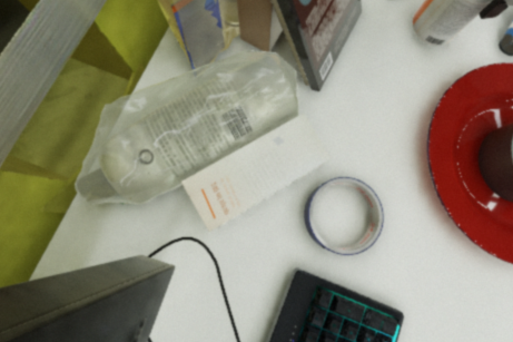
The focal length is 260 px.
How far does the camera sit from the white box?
Maybe 26.2 centimetres.
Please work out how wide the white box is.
Best guess: 5.5 centimetres.
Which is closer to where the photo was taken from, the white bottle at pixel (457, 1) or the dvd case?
The dvd case, it seems.
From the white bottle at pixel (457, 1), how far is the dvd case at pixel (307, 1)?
I'd say 18.3 centimetres.
